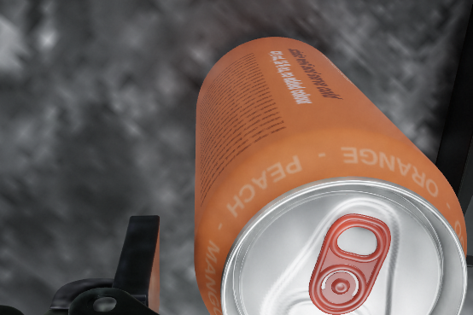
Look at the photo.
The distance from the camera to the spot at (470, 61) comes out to 27 cm.
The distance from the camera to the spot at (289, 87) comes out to 18 cm.
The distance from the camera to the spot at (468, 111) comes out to 27 cm.
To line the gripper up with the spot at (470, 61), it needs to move 8 cm to the right.
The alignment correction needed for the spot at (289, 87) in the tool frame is 1 cm to the left and 3 cm up.
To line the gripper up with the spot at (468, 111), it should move 8 cm to the right and 1 cm up.
